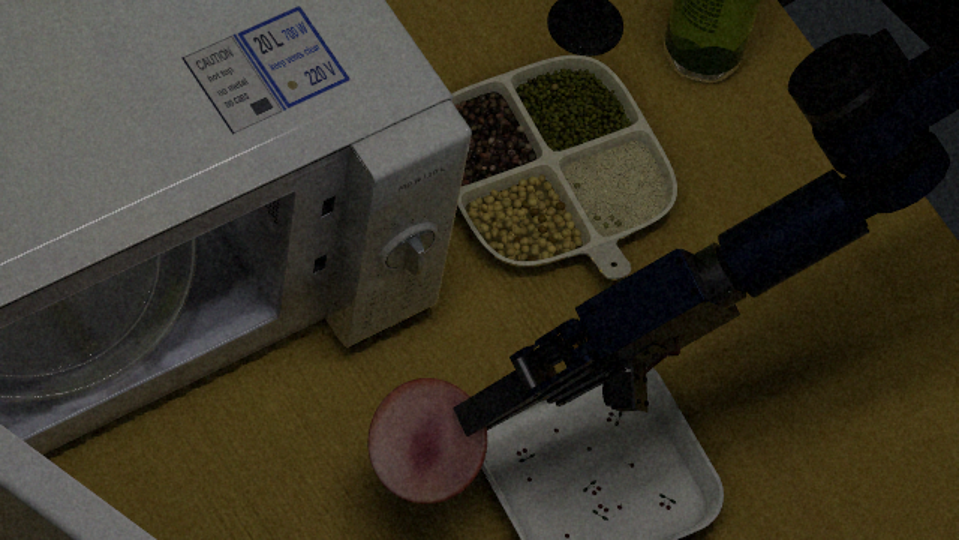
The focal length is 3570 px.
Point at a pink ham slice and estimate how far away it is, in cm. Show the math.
Pixel: (415, 425)
Edges: (427, 378), (427, 503)
Span in pixels = 503 - 378 = 125 px
True span ≈ 8.5 cm
Depth = focal length × true span / span in pixels = 3570 × 8.5 / 125 = 242.8 cm
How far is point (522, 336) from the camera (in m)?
2.585
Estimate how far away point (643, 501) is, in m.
2.521
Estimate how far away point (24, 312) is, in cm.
229.0
